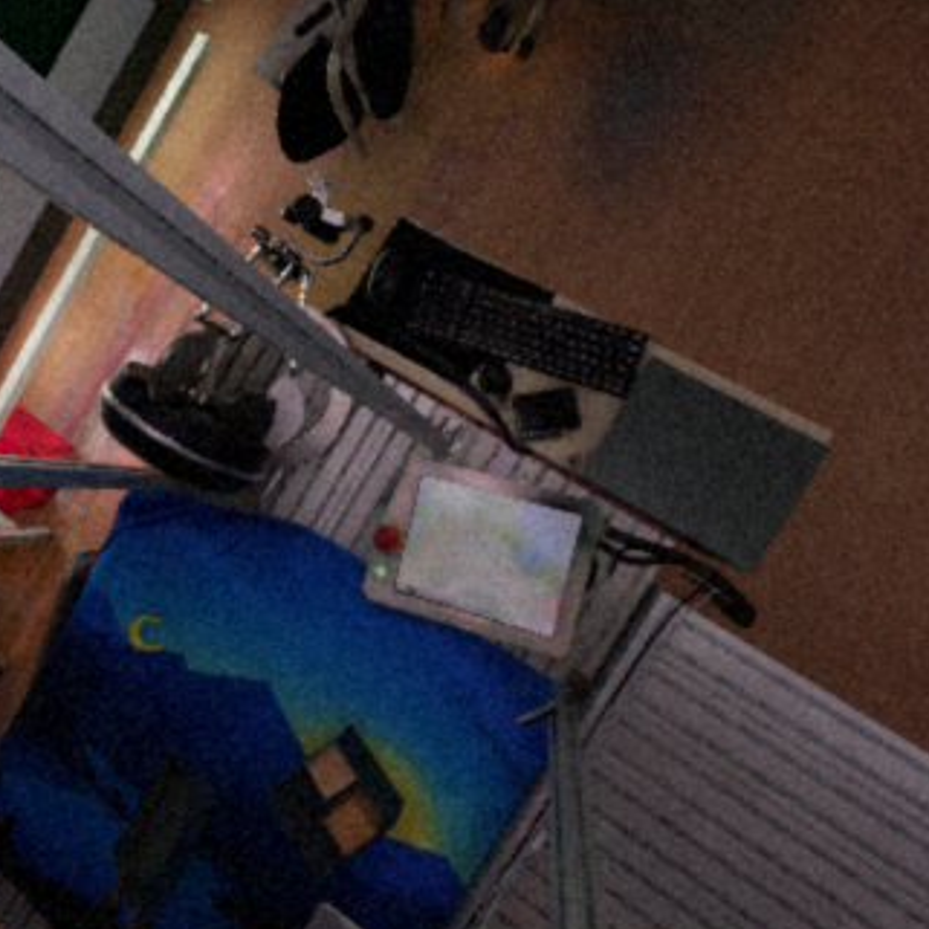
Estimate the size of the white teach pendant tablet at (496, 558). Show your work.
Real size ≈ 31.9 cm
Edges: (376, 527), (587, 582)
Size in pixels = sqrt((587 - 376)^2 + (582 - 527)^2) = 218 px
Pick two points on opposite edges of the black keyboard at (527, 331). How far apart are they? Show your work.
Real size ≈ 35.7 cm
Edges: (420, 297), (637, 367)
Size in pixels = sqrt((637 - 420)^2 + (367 - 297)^2) = 228 px
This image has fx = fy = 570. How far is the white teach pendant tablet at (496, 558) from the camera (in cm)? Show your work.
Depth = focal length * real size / size in pixels = 570 * 31.9 / 218 = 83.4 cm
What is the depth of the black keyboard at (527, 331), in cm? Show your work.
Depth = focal length * real size / size in pixels = 570 * 35.7 / 228 = 89.2 cm
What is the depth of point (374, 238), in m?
1.767
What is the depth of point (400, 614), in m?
0.909
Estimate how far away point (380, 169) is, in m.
1.779
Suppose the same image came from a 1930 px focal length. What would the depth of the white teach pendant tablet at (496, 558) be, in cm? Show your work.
Depth = focal length * real size / size in pixels = 1930 * 31.9 / 218 = 282.4 cm
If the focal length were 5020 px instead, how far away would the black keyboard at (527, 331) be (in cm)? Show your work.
Depth = focal length * real size / size in pixels = 5020 * 35.7 / 228 = 786.0 cm
